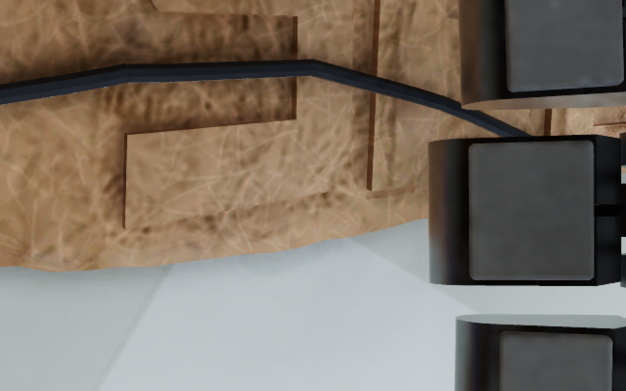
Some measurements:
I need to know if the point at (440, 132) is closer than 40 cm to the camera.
Yes.
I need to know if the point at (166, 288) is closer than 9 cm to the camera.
No.
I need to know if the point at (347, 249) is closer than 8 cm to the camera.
No.
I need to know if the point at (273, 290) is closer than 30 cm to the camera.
Yes.
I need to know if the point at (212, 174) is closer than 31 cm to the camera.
Yes.
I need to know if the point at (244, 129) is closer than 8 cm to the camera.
No.
